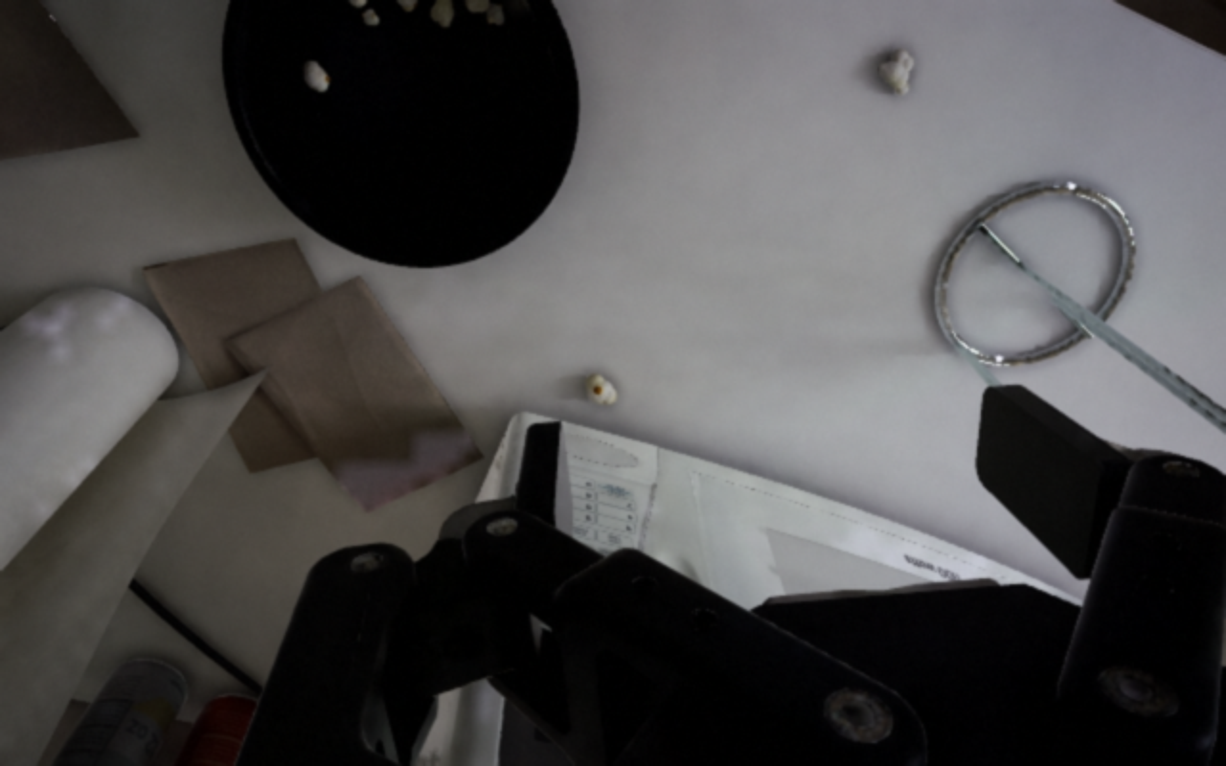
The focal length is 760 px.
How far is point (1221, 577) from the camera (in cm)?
8.2
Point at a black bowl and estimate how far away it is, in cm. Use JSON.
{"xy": [464, 119], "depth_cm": 44.6}
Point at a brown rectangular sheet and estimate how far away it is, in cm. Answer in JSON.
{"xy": [320, 347], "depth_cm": 51.6}
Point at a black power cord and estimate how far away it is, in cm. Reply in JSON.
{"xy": [232, 667], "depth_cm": 66.4}
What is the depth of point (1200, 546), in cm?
8.7
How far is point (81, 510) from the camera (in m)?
0.455
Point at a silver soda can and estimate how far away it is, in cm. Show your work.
Position in the image: (140, 709)
Edges: (92, 702), (160, 748)
Size in the image = √((160 − 92)² + (748 − 702)²) = 82 px
Actual size ≈ 6.6 cm
Distance from the camera = focal length × actual size ÷ size in the image = 760 × 6.6 ÷ 82 = 61.2 cm
